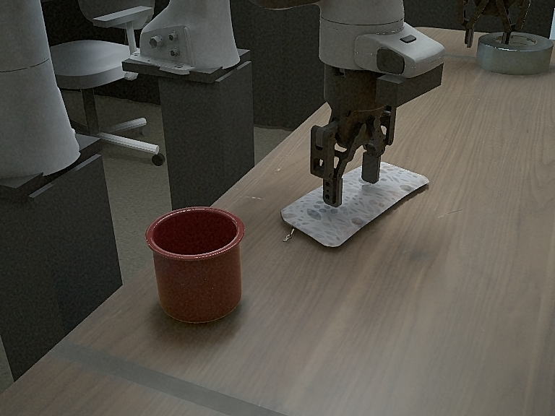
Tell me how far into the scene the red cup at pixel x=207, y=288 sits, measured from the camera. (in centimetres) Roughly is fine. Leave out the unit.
57
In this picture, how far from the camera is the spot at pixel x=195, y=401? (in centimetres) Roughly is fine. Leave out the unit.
51
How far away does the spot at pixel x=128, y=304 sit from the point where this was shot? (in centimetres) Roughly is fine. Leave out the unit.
62
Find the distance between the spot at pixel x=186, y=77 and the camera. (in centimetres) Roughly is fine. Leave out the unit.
122
